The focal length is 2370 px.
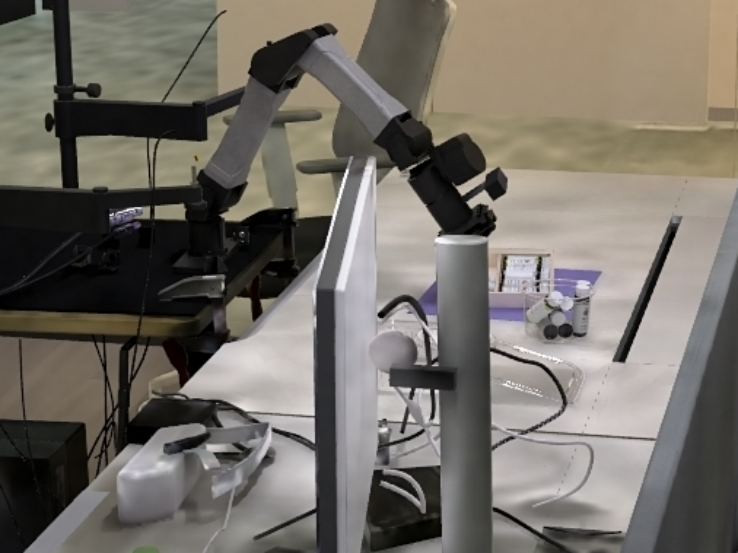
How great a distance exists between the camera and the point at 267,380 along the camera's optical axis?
343.9cm

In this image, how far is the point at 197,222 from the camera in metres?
3.958

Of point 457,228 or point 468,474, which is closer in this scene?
point 468,474

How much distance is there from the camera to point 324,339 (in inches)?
87.80

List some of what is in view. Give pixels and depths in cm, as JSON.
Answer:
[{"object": "chair", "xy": [412, 63], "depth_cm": 540.7}, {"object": "clear bowl", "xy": [546, 327], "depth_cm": 360.7}]

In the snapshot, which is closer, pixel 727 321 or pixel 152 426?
pixel 727 321

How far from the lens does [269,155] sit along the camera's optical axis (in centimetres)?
561.4

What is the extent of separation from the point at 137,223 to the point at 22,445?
424mm

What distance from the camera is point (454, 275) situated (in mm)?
2510

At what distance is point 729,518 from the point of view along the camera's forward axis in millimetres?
2663

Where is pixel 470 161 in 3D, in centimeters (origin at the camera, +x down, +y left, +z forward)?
(-18.0, -15.8, 370.4)

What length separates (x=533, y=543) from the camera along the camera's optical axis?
2.818 meters

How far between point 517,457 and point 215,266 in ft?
3.028

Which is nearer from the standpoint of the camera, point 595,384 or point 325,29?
point 595,384

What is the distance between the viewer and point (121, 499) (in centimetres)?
287.0

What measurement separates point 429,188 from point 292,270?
1.746 ft

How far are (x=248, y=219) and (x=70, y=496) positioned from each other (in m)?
0.584

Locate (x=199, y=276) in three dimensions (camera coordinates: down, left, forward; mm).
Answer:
(0, 268, 3736)
